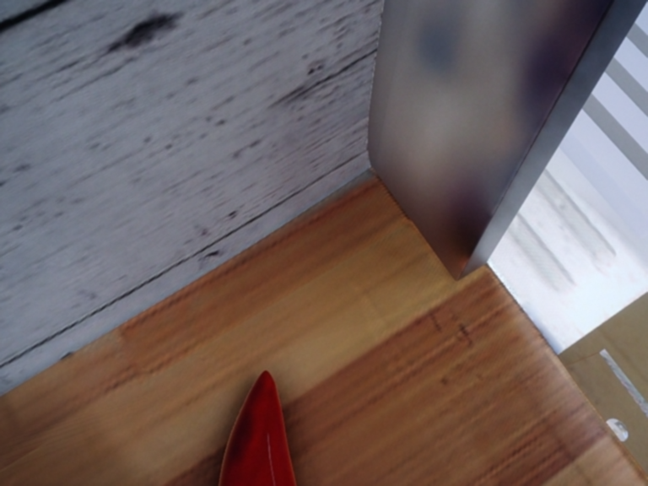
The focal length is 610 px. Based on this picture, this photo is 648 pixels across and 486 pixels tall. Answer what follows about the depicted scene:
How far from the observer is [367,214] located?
206 millimetres

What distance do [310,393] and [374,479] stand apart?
31mm

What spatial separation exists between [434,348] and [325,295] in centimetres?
3.8

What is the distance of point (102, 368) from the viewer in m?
0.19

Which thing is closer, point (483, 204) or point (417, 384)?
point (483, 204)

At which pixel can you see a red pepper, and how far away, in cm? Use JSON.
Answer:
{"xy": [263, 445], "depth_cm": 16.2}

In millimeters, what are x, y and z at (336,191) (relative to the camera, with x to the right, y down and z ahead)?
(4, -18, 209)

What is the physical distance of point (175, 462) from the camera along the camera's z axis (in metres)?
0.18

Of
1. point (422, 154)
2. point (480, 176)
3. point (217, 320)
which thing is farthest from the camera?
point (217, 320)

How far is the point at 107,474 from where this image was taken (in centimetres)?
17.6

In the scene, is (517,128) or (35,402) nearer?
(517,128)

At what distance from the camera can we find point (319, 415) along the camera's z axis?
0.18m

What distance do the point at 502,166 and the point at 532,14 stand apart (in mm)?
40

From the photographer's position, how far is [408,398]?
0.18 m

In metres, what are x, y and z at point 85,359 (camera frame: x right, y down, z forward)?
(-0.074, 0.036, 0.187)

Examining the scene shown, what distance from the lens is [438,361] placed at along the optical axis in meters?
0.19

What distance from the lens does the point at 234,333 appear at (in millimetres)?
191

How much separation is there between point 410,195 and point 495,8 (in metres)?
0.09
